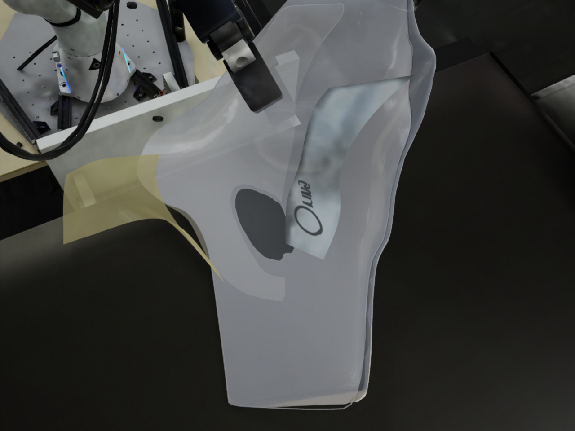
Am I right that pixel (457, 127) is closer to the camera than the translucent plastic bag seen at (272, 201), or not?
A. No B. Yes
A. No

Am I right that pixel (285, 407) is closer to the camera than pixel (566, 204), or not?
A. Yes B. No
A. Yes

Am I right that pixel (155, 345) is closer to the camera than pixel (55, 76), or not?
A. No B. Yes
B. Yes

Am I right that pixel (201, 74) is closer to the camera than pixel (145, 254), or not?
A. No B. Yes
A. No

Calculate the distance from the translucent plastic bag seen at (272, 201) to pixel (285, 407).
A. 6.9 inches B. 4.9 inches
B. 4.9 inches

Measure how far pixel (55, 76) and pixel (566, 204) are from each other.
A. 23.7 inches B. 52.1 inches
B. 52.1 inches

